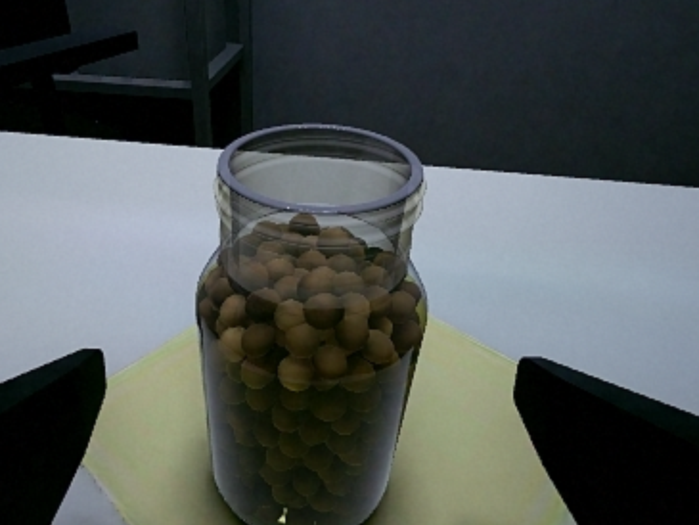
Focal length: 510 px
Q1. Work out how far the point at (563, 481) is from the clear jar located at (313, 336). Use a full sentence.
A1. Measured in 3D, the distance from the point at (563, 481) to the clear jar located at (313, 336) is 5.2 centimetres.

Q2. Range to the clear jar located at (313, 336)? Use a full sentence.
A2. The estimated depth of the clear jar located at (313, 336) from the camera is 8.6 centimetres.

Q3. How far away does the point at (157, 410) sit from the point where this was shot? Use a full sentence.
A3. The point at (157, 410) has a depth from the camera of 14.4 centimetres.

Q4. The point at (10, 343) — depth? Use a full sentence.
A4. From the lens, the point at (10, 343) is about 15.8 centimetres away.

